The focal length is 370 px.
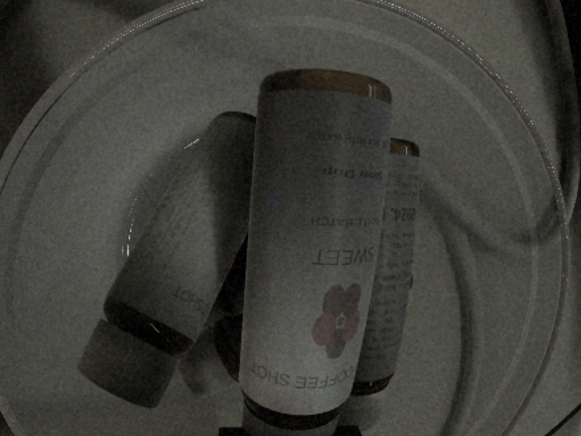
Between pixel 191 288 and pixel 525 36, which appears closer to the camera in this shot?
pixel 191 288

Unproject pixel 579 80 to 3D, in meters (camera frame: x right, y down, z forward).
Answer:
(0.168, -0.077, 0.155)

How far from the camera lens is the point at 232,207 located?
8.6cm

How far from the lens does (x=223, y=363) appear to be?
0.334 feet

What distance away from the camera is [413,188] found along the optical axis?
0.083 metres

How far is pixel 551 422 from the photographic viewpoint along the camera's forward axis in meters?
0.185

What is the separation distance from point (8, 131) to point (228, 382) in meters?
0.114

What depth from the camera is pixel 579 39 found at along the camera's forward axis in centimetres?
14.0

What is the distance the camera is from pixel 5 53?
0.312 ft

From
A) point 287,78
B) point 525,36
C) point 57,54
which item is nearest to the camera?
point 287,78

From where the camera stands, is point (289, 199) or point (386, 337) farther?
point (386, 337)

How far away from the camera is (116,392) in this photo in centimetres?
6.3

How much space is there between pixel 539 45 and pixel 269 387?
19.8 centimetres

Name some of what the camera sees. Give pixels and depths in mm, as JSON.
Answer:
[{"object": "small bottle", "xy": [296, 358], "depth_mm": 58}]

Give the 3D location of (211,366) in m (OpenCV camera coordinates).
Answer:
(-0.023, 0.044, 0.100)

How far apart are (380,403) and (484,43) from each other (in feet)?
0.495

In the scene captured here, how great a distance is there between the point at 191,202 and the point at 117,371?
4.1 centimetres

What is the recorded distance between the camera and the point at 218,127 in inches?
3.70
